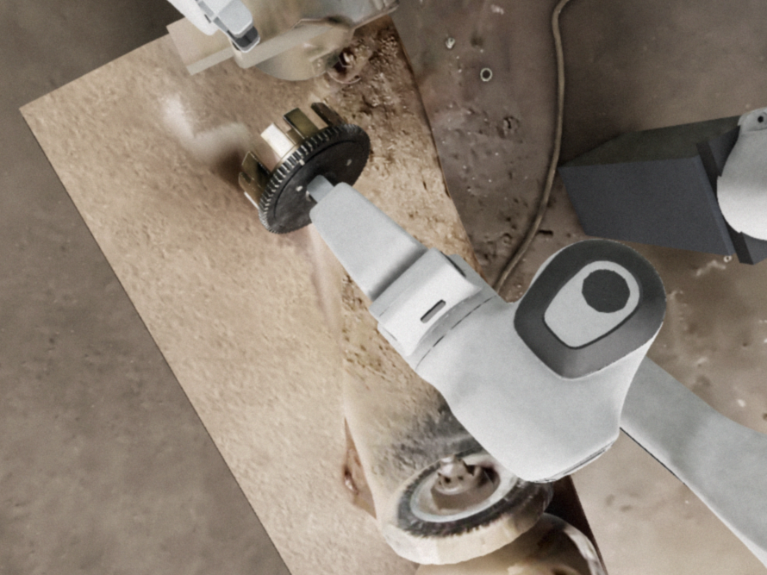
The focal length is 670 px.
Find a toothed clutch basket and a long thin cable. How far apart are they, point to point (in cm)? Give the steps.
Toothed clutch basket: pixel (326, 154), depth ≈ 53.3 cm
Long thin cable: pixel (553, 165), depth ≈ 122.3 cm
Difference across the image ≈ 42.1 cm
Depth difference = 122.3 − 53.3 = 69.0 cm
Distance = √(difference across the image² + depth difference²) = √(42.1² + 69.0²) = 80.8 cm
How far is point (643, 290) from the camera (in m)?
0.459
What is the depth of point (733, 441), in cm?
52.0
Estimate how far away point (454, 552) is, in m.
0.614
